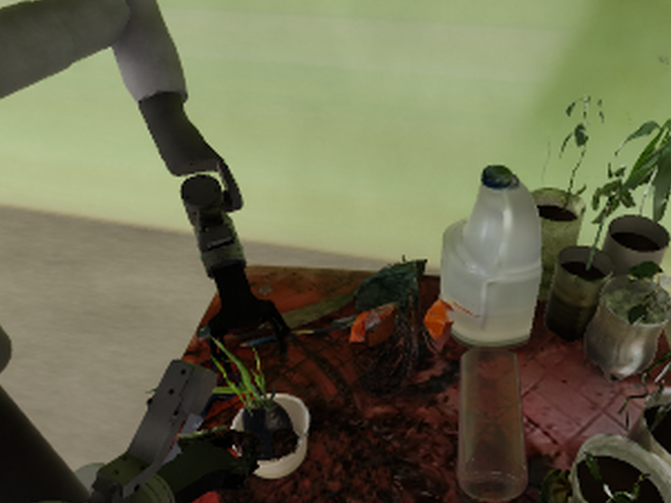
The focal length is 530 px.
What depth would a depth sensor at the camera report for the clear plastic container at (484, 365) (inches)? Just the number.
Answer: 28.6
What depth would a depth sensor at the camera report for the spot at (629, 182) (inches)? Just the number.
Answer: 28.5
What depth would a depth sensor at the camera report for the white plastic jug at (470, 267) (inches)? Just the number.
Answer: 29.5
